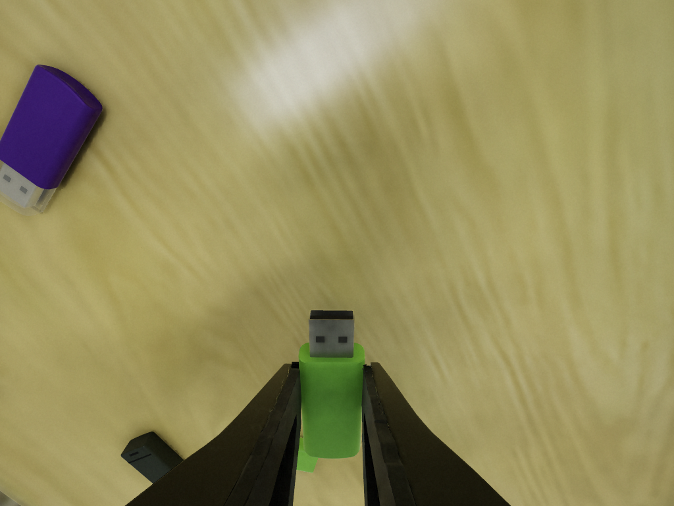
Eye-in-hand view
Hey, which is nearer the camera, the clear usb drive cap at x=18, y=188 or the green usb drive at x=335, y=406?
The green usb drive is closer.

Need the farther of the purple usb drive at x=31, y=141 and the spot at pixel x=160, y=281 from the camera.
That would be the spot at pixel x=160, y=281.

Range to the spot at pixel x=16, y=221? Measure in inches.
I'd say 5.1 inches.

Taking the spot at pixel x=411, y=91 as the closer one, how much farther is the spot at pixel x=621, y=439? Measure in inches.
Roughly 2.4 inches farther from the camera.

